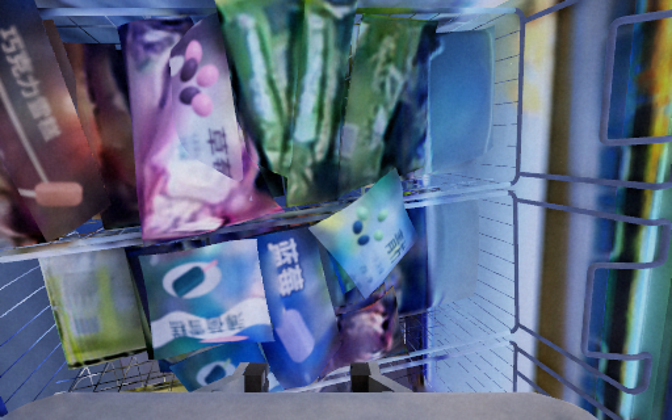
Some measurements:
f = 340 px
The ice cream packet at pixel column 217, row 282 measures 99 millimeters across.
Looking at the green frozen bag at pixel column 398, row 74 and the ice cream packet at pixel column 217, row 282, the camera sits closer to the ice cream packet.
